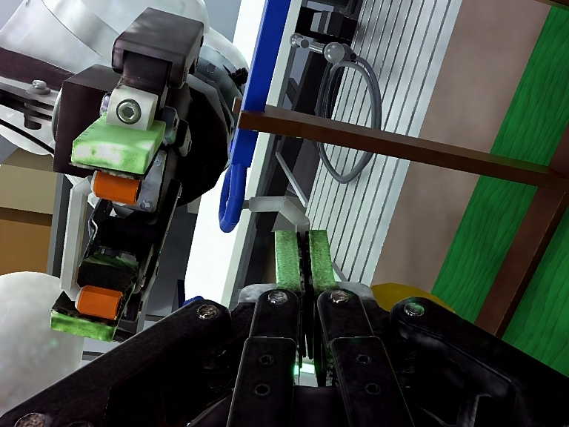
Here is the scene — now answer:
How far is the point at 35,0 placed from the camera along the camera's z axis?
37.2cm

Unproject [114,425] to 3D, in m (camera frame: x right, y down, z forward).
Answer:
(-0.035, 0.043, 0.109)

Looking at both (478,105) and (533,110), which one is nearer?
(533,110)

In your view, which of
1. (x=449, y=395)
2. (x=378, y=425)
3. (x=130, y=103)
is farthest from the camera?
(x=130, y=103)

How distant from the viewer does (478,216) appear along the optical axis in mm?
246

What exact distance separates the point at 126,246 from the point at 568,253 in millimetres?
178

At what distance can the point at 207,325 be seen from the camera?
0.434 feet

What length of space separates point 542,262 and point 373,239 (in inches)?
17.50

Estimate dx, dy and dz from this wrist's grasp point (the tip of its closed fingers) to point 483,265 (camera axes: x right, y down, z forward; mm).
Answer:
(81, 6, 49)

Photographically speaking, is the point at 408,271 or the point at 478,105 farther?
the point at 408,271

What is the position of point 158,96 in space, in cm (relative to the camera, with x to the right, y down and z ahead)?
(-4.6, -4.3, 19.8)

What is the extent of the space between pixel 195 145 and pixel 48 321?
277mm

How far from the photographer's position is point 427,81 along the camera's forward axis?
0.577 metres

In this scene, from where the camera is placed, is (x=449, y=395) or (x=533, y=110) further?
(x=533, y=110)

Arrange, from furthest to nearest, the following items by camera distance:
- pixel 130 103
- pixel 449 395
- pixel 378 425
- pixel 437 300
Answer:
pixel 437 300 > pixel 130 103 > pixel 449 395 > pixel 378 425

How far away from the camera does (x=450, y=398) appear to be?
0.140 metres

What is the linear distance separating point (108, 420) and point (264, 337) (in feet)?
0.120

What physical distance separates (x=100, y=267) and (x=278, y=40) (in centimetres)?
12.3

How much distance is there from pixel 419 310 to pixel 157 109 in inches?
4.80

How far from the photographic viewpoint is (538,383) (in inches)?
4.46

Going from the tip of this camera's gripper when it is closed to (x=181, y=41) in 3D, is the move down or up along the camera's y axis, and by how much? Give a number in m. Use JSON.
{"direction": "up", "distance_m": 0.085}

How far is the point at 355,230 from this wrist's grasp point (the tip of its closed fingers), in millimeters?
514

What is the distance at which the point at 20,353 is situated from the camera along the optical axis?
45.7cm

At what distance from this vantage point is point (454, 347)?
0.125 m

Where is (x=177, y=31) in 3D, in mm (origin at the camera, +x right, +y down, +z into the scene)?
(-45, -76, 223)

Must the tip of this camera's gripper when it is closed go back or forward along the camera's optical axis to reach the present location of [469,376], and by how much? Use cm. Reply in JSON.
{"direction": "back", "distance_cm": 6.5}

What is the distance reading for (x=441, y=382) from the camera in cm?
14.1
